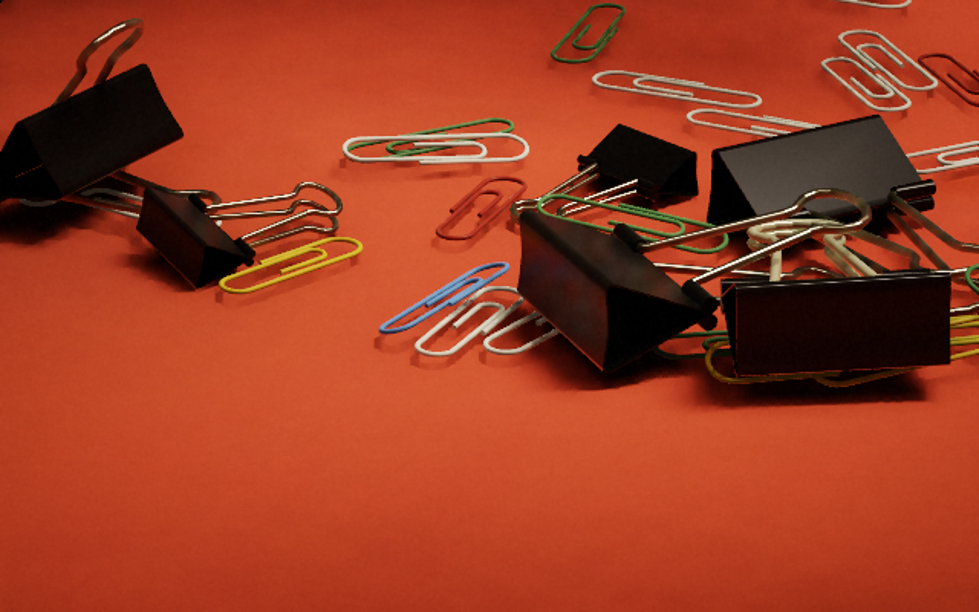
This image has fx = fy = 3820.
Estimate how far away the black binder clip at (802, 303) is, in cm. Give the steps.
Physical size ≈ 3.5 cm
Opposite edges: (720, 308), (951, 296)
Apparent size = √((951 - 720)² + (308 - 296)²) = 231 px
Depth = focal length × physical size / apparent size = 3820 × 3.5 / 231 = 57.9 cm
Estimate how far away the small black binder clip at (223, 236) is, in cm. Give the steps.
Physical size ≈ 3.1 cm
Opposite edges: (147, 239), (334, 232)
Apparent size = √((334 - 147)² + (239 - 232)²) = 187 px
Depth = focal length × physical size / apparent size = 3820 × 3.1 / 187 = 63.3 cm
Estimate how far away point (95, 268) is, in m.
0.60
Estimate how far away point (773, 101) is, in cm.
66.4
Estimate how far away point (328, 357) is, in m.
0.57
